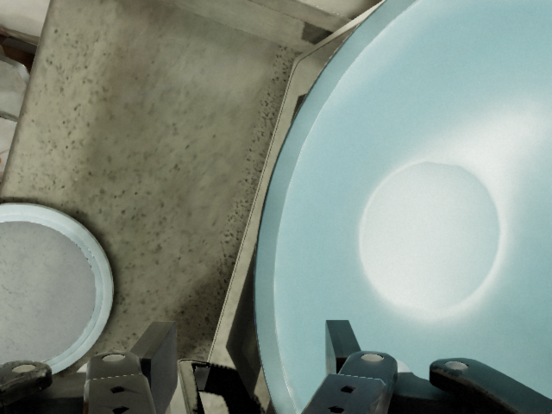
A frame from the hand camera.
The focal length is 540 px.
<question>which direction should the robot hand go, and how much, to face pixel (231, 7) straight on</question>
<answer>Left: 3.6 centimetres / up: 22.2 centimetres</answer>
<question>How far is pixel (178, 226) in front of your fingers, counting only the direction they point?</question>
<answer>Around 42.5 centimetres</answer>
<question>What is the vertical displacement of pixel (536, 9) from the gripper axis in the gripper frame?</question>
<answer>Up: 14.3 centimetres</answer>
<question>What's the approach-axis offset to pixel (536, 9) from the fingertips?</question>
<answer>Around 11.2 centimetres</answer>
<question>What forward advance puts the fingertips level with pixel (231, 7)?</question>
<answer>Around 37.0 centimetres</answer>
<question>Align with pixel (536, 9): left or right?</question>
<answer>Right</answer>
